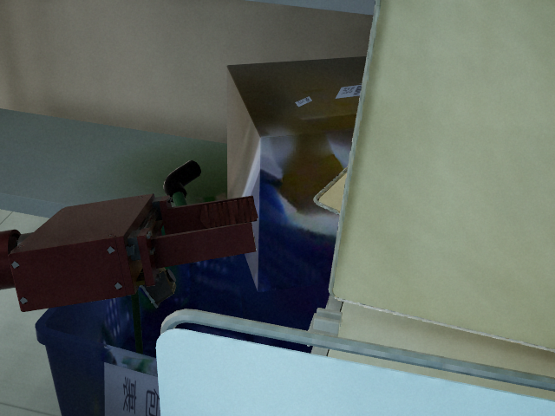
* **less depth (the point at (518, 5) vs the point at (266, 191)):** point at (518, 5)
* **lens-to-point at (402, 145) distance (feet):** 1.9
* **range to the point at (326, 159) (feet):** 5.0
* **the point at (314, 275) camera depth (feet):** 5.5
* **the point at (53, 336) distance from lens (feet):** 5.0
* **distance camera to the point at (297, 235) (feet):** 5.3
